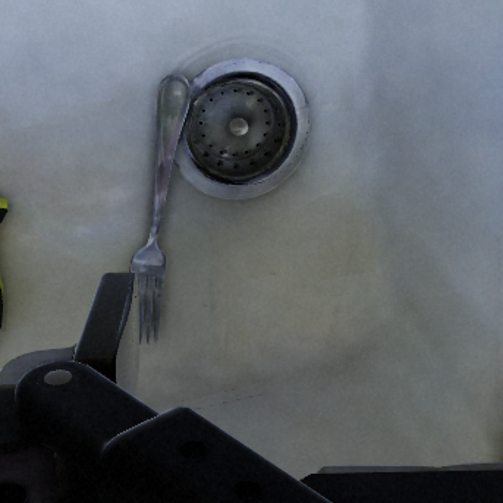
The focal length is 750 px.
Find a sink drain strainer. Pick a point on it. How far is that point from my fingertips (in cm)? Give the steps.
Where the fingertips would meet: pixel (334, 286), depth ≈ 16.8 cm
Sink drain strainer: pixel (238, 119), depth ≈ 58.1 cm
Ahead = object depth - fingertip depth = 58.1 - 16.8 = 41.3 cm
Right of the fingertips ≈ -2.2 cm
Down from the fingertips ≈ -5.5 cm
Distance = √(ahead² + right² + down²) = √(41.3² + (-2.2)² + (-5.5)²) = 41.7 cm
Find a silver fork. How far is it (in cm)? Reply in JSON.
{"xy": [144, 260], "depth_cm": 58.9}
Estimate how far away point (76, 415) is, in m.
0.097
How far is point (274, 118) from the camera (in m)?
0.598
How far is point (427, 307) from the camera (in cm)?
58.8
